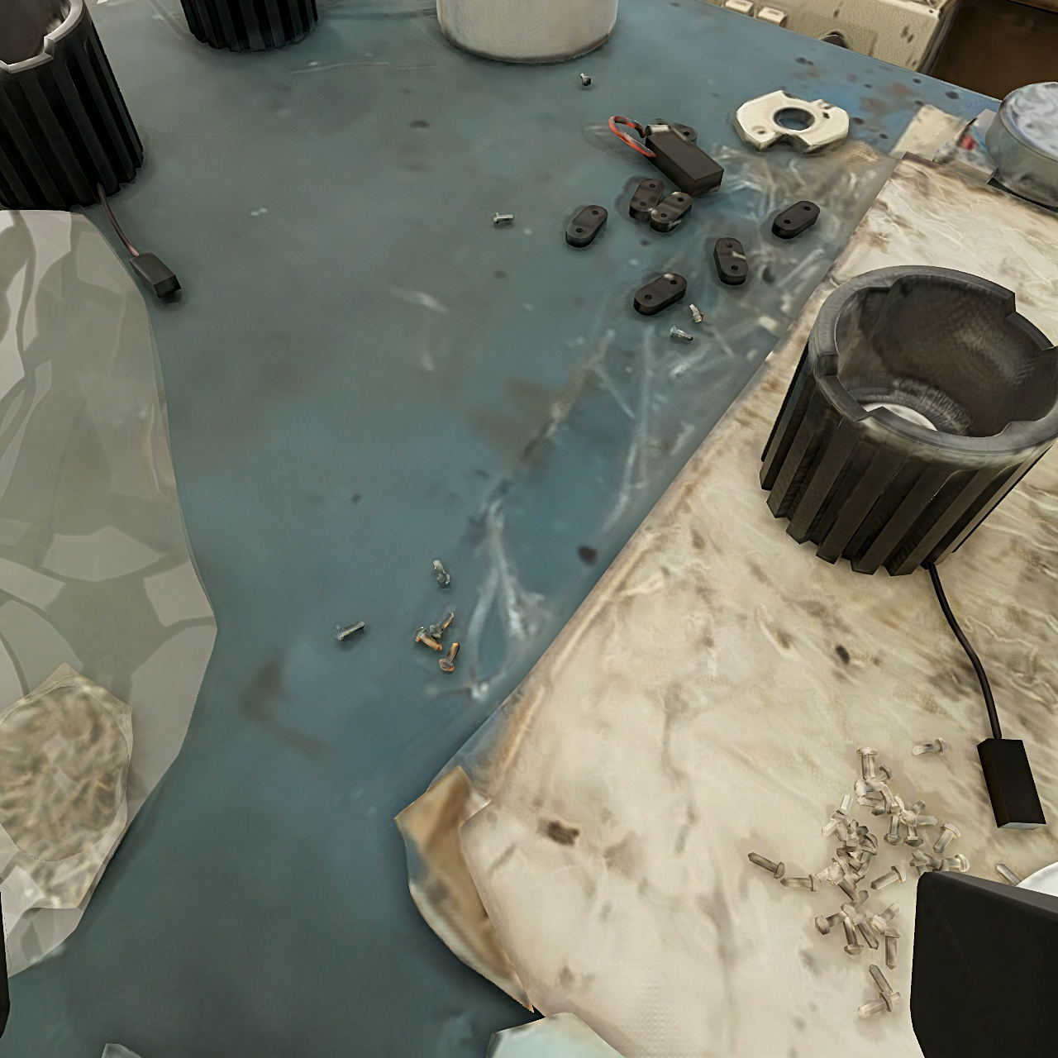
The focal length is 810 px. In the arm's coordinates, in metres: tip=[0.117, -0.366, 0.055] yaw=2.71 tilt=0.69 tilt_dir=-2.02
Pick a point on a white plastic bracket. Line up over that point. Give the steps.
White plastic bracket: pixel (827, 119)
Spot straight below the gripper: (491, 1005)
Offset right in the image ≈ 0.132 m
Offset up in the image ≈ 0.317 m
Image right, in the arm's axes = (cos(yaw), sin(yaw)) = (cos(2.71), sin(2.71)) = (-0.908, 0.418)
Image up, in the arm's axes = (-sin(yaw), cos(yaw)) = (-0.418, -0.908)
Move = offset right * image right + offset up * image up = 0.132 * (-0.908, 0.418) + 0.317 * (-0.418, -0.908) = (-0.252, -0.233) m
Target = tip + move = (0.117, -0.366) + (-0.252, -0.233) = (-0.135, -0.599) m
Length of the move = sqrt((-0.252)^2 + (-0.233)^2) = 0.343 m
Lined up to begin with (within 0.02 m)? 0.343 >= 0.02, so no
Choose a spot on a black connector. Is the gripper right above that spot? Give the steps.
Black connector: pixel (679, 164)
Spot straight below the gripper: (491, 1005)
Offset right in the image ≈ 0.066 m
Offset up in the image ≈ 0.278 m
Image right, in the arm's axes = (cos(yaw), sin(yaw)) = (cos(2.71), sin(2.71)) = (-0.908, 0.418)
Image up, in the arm's axes = (-sin(yaw), cos(yaw)) = (-0.418, -0.908)
Move = offset right * image right + offset up * image up = 0.066 * (-0.908, 0.418) + 0.278 * (-0.418, -0.908) = (-0.176, -0.225) m
Target = tip + move = (0.117, -0.366) + (-0.176, -0.225) = (-0.059, -0.591) m
Length of the move = sqrt((-0.176)^2 + (-0.225)^2) = 0.286 m
Lined up (within 0.02 m)? 0.286 >= 0.02, so no
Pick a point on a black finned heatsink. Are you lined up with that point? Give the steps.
Black finned heatsink: pixel (892, 489)
Spot straight below the gripper: (491, 1005)
Offset right in the image ≈ 0.094 m
Offset up in the image ≈ 0.105 m
Image right, in the arm's axes = (cos(yaw), sin(yaw)) = (cos(2.71), sin(2.71)) = (-0.908, 0.418)
Image up, in the arm's axes = (-sin(yaw), cos(yaw)) = (-0.418, -0.908)
Move = offset right * image right + offset up * image up = 0.094 * (-0.908, 0.418) + 0.105 * (-0.418, -0.908) = (-0.129, -0.056) m
Target = tip + move = (0.117, -0.366) + (-0.129, -0.056) = (-0.012, -0.422) m
Length of the move = sqrt((-0.129)^2 + (-0.056)^2) = 0.141 m
Lined up (within 0.02 m)? 0.141 >= 0.02, so no
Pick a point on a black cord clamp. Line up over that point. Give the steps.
Black cord clamp: pixel (736, 262)
Spot straight below the gripper: (491, 1005)
Offset right in the image ≈ 0.082 m
Offset up in the image ≈ 0.227 m
Image right, in the arm's axes = (cos(yaw), sin(yaw)) = (cos(2.71), sin(2.71)) = (-0.908, 0.418)
Image up, in the arm's axes = (-sin(yaw), cos(yaw)) = (-0.418, -0.908)
Move = offset right * image right + offset up * image up = 0.082 * (-0.908, 0.418) + 0.227 * (-0.418, -0.908) = (-0.169, -0.172) m
Target = tip + move = (0.117, -0.366) + (-0.169, -0.172) = (-0.052, -0.538) m
Length of the move = sqrt((-0.169)^2 + (-0.172)^2) = 0.241 m
Lined up to begin with (within 0.02 m)? 0.241 >= 0.02, so no
